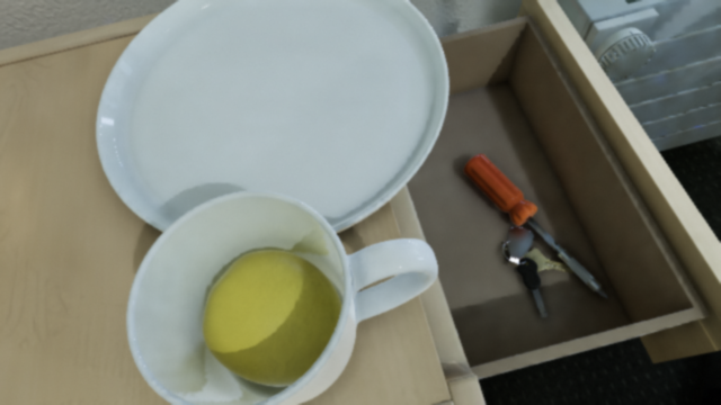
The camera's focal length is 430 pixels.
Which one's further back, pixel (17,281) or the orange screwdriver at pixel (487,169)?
Between pixel (17,281) and the orange screwdriver at pixel (487,169), the greater distance from the camera belongs to the orange screwdriver at pixel (487,169).
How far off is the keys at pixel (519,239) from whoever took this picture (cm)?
The camera sees the keys at pixel (519,239) at a depth of 45.2cm.
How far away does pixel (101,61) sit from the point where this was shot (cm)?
The depth of pixel (101,61) is 38.1cm.
